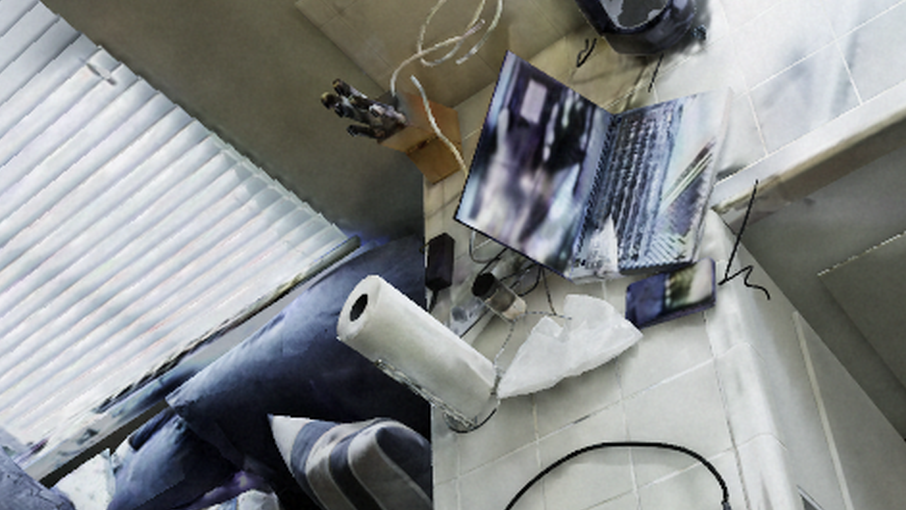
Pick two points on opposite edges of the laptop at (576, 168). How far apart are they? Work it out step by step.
Real span ≈ 37.9 cm
Edge pixels: (477, 147), (711, 197)
Span in pixels = √((711 − 477)² + (197 − 147)²) = 239 px
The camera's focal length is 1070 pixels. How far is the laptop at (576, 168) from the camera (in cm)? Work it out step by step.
Distance from the camera = focal length × real span / span in pixels = 1070 × 37.9 / 239 = 169.7 cm
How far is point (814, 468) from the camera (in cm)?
154.2
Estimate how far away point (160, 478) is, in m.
2.615
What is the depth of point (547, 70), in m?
2.068
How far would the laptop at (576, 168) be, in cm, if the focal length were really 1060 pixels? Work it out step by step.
Distance from the camera = focal length × real span / span in pixels = 1060 × 37.9 / 239 = 168.1 cm
